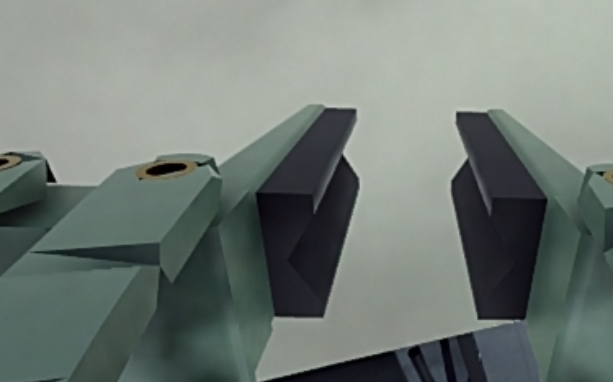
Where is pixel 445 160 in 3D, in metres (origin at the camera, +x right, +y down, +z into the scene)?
(0.065, -0.014, 0.174)

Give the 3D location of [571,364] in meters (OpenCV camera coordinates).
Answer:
(0.033, 0.022, 0.043)

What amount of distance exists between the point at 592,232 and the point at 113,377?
41 millimetres

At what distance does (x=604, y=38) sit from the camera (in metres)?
0.139

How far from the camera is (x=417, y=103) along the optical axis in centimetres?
17.0

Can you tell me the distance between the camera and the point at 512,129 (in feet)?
0.242

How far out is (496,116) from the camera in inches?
3.30

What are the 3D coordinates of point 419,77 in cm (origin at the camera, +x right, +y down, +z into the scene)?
(5.0, -4.8, 16.6)

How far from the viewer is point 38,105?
21.7cm

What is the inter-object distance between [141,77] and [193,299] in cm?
16.8

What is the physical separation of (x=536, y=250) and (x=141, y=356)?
5.3 centimetres

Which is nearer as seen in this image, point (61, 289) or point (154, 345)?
point (61, 289)

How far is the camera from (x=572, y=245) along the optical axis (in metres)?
0.039

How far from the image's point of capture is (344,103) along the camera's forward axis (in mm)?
179

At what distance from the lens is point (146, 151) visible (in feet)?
0.696

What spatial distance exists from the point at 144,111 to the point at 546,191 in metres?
0.187

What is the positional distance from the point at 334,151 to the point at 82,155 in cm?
18.0

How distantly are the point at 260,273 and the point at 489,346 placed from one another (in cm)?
119.2

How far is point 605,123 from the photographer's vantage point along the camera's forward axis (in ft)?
0.488
